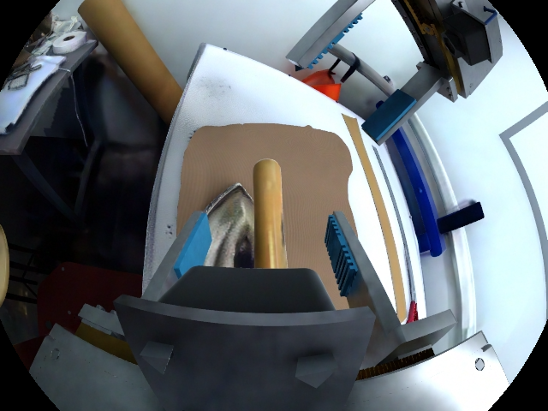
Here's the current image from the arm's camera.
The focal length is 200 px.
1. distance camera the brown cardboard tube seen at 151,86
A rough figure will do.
51 centimeters
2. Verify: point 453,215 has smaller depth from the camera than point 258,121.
No
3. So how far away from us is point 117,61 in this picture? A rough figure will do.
40 centimeters
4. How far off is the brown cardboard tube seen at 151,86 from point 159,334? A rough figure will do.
76 centimeters
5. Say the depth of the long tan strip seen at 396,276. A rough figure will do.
45 centimeters
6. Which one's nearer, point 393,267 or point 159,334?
Point 159,334
